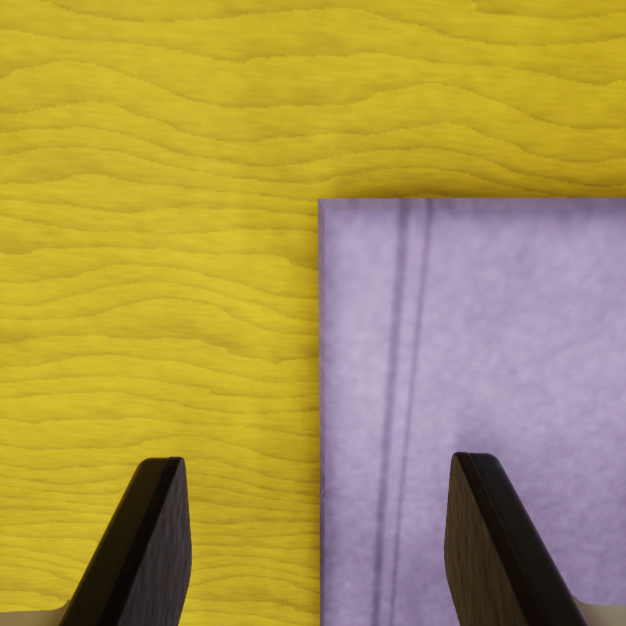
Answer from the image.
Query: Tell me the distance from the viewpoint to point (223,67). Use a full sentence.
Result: The distance from the camera to point (223,67) is 10.7 centimetres.
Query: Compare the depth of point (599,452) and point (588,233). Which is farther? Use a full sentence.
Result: Depth comparison of point (599,452) and point (588,233): the farther is point (599,452).
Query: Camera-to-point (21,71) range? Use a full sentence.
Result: In camera coordinates, point (21,71) has a depth of 10.8 centimetres.
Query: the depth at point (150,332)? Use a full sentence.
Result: Measured from the camera, point (150,332) is 13.0 centimetres away.
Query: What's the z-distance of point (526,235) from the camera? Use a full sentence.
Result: Point (526,235) lies at roughly 10.6 centimetres from the camera.
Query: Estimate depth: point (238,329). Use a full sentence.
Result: Relative to the camera, point (238,329) sits at a depth of 13.0 centimetres.
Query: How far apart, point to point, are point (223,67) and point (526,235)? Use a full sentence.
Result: Point (223,67) and point (526,235) sit about 6.1 centimetres from each other.
